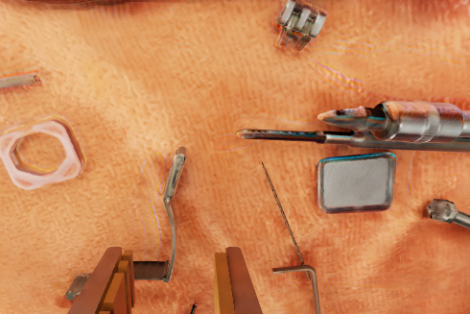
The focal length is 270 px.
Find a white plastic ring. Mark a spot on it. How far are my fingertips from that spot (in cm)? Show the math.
Where the fingertips would meet: at (174, 273), depth: about 7.2 cm
White plastic ring: at (56, 126), depth: about 8.0 cm
Ahead = object depth - fingertip depth = 8.0 - 7.2 = 0.8 cm
Right of the fingertips: about -3.7 cm
Down from the fingertips: about -4.0 cm
Distance = sqrt(ahead^2 + right^2 + down^2) = sqrt(0.8^2 + (-3.7)^2 + (-4.0)^2) = 5.5 cm
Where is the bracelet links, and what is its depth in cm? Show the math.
Pixel: (298, 21)
Edges: (278, 15), (317, 35)
Apparent span = sqrt((317 - 278)^2 + (35 - 15)^2) = 44 px
True span: about 1.2 cm
Distance from the camera = focal length * true span / apparent span = 270 * 1.2 / 44 = 7.4 cm
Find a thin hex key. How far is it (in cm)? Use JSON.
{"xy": [315, 293], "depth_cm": 9.3}
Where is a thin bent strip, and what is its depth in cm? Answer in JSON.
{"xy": [180, 157], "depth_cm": 7.6}
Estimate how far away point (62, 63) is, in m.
0.079
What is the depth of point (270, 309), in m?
0.100
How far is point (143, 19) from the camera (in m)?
0.076
